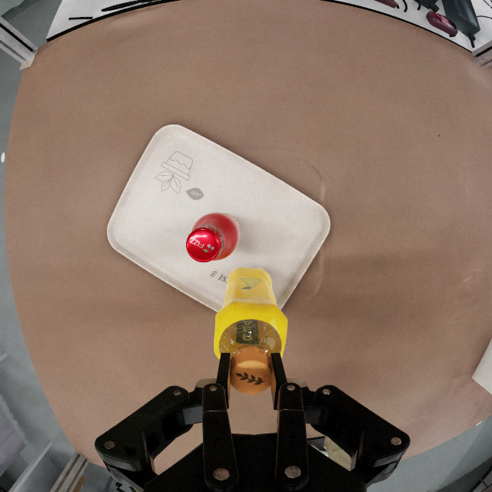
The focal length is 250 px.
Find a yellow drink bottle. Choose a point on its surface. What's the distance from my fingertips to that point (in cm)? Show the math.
Where the fingertips would meet: at (250, 364), depth ≈ 16.3 cm
Yellow drink bottle: at (265, 331), depth ≈ 18.2 cm
Ahead = object depth - fingertip depth = 18.2 - 16.3 = 1.9 cm
Right of the fingertips ≈ 1.1 cm
Down from the fingertips ≈ -1.9 cm
Distance = √(ahead² + right² + down²) = √(1.9² + 1.1² + (-1.9)²) = 2.9 cm
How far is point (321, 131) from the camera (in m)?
0.35
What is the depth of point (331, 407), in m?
0.10
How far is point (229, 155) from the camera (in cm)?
35.0
